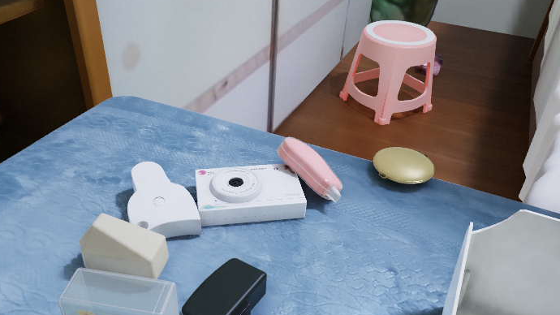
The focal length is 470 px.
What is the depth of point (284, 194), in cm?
40.3
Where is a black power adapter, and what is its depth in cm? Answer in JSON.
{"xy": [235, 279], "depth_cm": 32.2}
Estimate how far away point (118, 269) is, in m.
0.339
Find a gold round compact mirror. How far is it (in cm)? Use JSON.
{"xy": [389, 158], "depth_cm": 45.0}
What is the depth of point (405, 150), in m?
0.461
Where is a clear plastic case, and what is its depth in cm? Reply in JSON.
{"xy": [131, 301], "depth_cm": 28.0}
